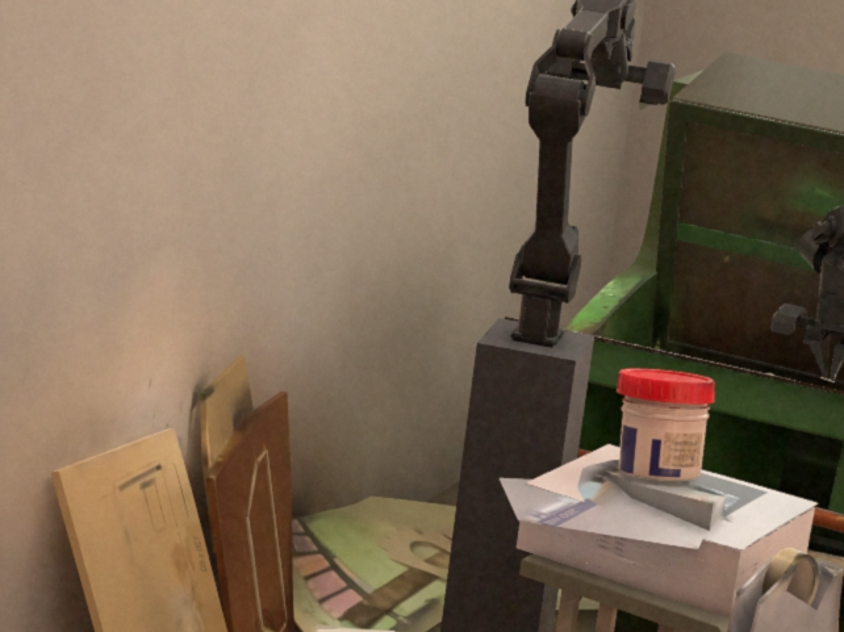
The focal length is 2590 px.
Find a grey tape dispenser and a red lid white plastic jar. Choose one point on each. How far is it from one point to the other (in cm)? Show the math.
Grey tape dispenser: pixel (765, 618), depth ≈ 301.3 cm
Red lid white plastic jar: pixel (663, 436), depth ≈ 328.7 cm
Difference across the image ≈ 22.9 cm
Depth difference = 328.7 − 301.3 = 27.4 cm
Distance = √(difference across the image² + depth difference²) = √(22.9² + 27.4²) = 35.7 cm
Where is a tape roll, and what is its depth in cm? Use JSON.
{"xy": [781, 559], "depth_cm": 304.6}
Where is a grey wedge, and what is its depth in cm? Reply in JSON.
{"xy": [697, 506], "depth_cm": 321.0}
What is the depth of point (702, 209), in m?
4.486
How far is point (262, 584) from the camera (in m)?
4.638
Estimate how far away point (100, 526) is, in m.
4.125
